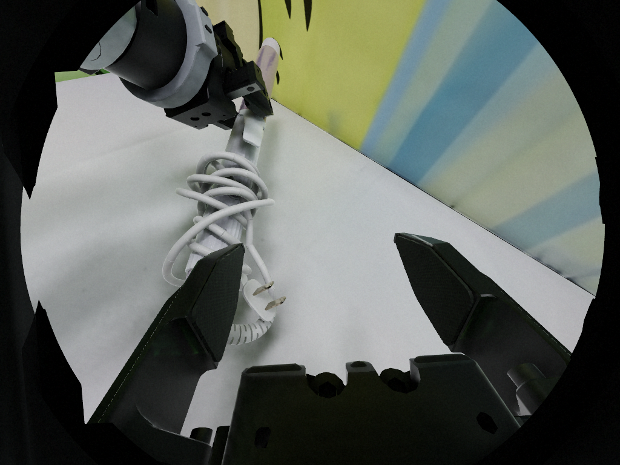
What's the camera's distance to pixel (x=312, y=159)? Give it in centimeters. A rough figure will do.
approx. 34 cm
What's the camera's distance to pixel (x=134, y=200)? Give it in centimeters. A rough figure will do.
approx. 24 cm
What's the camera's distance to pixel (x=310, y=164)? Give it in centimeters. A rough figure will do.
approx. 34 cm
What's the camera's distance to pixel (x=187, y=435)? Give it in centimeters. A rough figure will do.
approx. 15 cm
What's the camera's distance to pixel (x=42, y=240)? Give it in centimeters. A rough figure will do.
approx. 20 cm
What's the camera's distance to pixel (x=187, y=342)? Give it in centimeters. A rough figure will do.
approx. 6 cm
